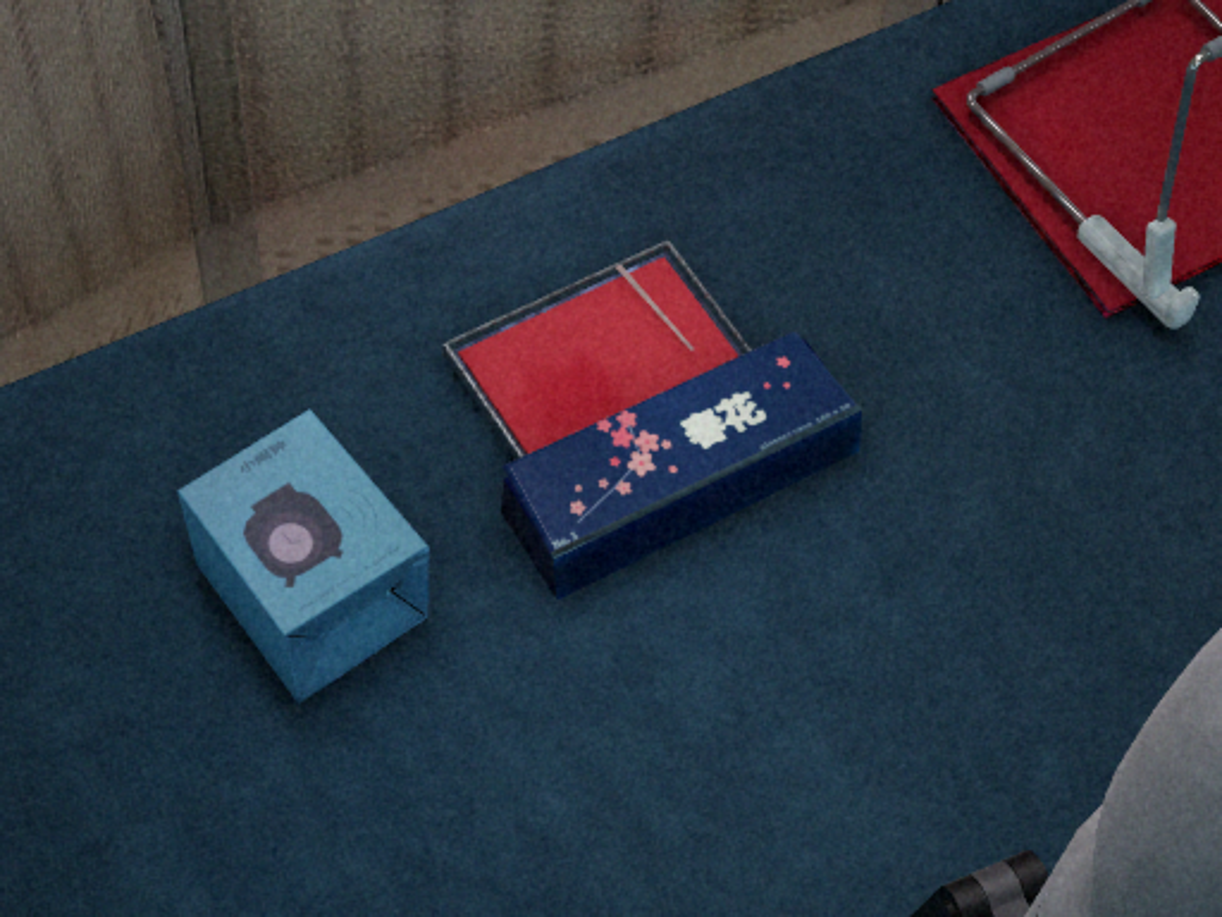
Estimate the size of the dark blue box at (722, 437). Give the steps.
Actual size ≈ 16.7 cm
Edges: (517, 539), (837, 381)
Apparent size = √((837 − 517)² + (539 − 381)²) = 357 px
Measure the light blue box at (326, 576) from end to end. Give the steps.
Actual size ≈ 10.7 cm
Edges: (241, 451), (376, 650)
Apparent size = √((376 − 241)² + (650 − 451)²) = 240 px
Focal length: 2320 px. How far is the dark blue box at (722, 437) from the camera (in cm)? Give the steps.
Depth = focal length × actual size / apparent size = 2320 × 16.7 / 357 = 108.5 cm
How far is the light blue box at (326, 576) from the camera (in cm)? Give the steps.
Depth = focal length × actual size / apparent size = 2320 × 10.7 / 240 = 103.4 cm
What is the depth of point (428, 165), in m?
1.643
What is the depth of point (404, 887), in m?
0.975
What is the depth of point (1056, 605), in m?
1.066
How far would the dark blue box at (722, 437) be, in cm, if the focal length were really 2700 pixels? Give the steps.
Depth = focal length × actual size / apparent size = 2700 × 16.7 / 357 = 126.3 cm
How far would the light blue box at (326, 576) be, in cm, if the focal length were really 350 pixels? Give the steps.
Depth = focal length × actual size / apparent size = 350 × 10.7 / 240 = 15.6 cm
